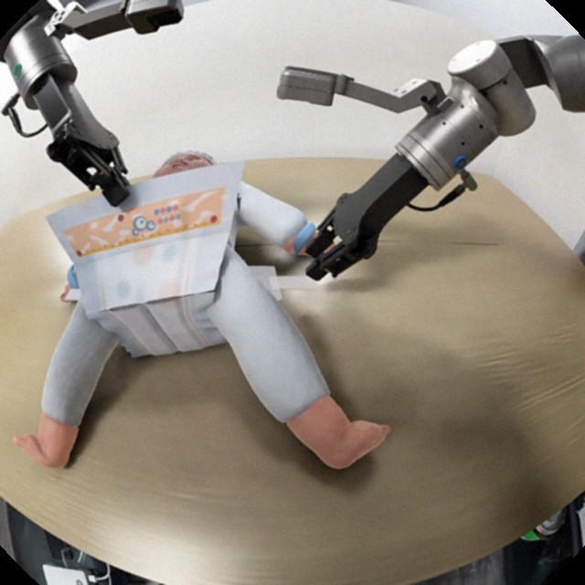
Give me the range from the camera to the white diaper at 132,295. Give it in centimeters. Roughly is fine. Answer: approximately 19 centimeters
How far is it from the baby doll at 256,320 over to point 539,375? Give it in centimeters. Roughly is fine. Answer: approximately 33 centimeters
what is distance of point 219,44 to the camera
Give it in centimeters. Roughly is fine. Answer: approximately 44 centimeters
Of point 218,113 and the baby doll at 256,320, is the latter farther from the camera? Answer yes or no. Answer: no
Is point 98,232 nearer the camera than point 276,570, or is it the reverse? Answer: point 276,570
please estimate depth for point 539,375
Give it in centimeters. Roughly is fine. Answer: approximately 21 centimeters
what depth is point 146,280 at
Give it in centimeters. Roughly is fine. Answer: approximately 19 centimeters
